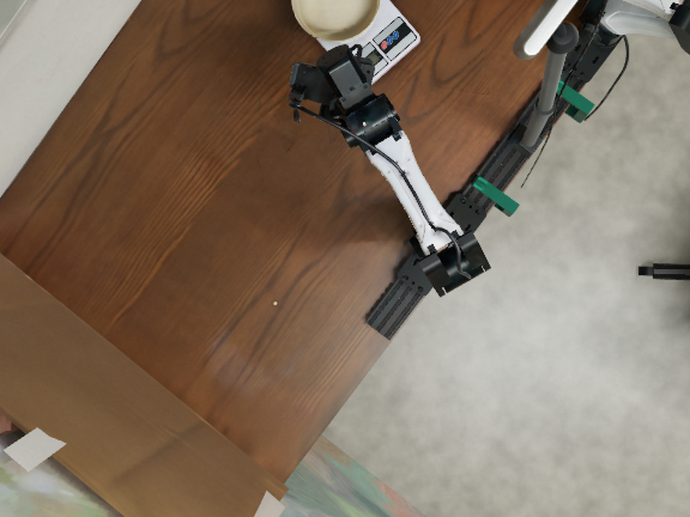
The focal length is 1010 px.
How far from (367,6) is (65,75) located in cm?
59.4

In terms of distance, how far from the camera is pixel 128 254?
201.1 centimetres

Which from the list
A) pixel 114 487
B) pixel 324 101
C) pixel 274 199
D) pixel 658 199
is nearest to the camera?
pixel 114 487

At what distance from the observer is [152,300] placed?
2004mm

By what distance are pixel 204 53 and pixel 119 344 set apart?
602 mm

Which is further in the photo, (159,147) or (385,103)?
(159,147)

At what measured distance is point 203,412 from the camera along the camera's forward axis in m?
1.990

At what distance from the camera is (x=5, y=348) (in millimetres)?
1631

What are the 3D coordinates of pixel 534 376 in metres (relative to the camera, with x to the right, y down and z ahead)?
(0.497, 0.309, 2.648)

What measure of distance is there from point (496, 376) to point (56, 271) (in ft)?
3.929

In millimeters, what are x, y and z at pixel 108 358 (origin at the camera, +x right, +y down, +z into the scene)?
(-452, 191, 1927)

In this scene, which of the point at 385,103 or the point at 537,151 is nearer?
the point at 385,103

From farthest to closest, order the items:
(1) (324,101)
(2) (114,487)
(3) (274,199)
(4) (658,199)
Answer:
(4) (658,199) > (3) (274,199) > (1) (324,101) > (2) (114,487)

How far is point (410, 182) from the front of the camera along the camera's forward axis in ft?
4.848

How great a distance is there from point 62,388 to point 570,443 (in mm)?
1465

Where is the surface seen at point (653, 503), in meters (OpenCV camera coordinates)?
(0.795, 0.631, 2.611)

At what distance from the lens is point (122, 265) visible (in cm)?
201.2

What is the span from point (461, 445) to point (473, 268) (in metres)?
1.250

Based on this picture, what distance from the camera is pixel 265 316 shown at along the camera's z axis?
6.492 feet

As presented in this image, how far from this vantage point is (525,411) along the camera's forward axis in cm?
265.0

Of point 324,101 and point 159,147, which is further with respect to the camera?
point 159,147

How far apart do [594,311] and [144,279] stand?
4.018ft

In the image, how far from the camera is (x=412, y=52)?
6.404 feet
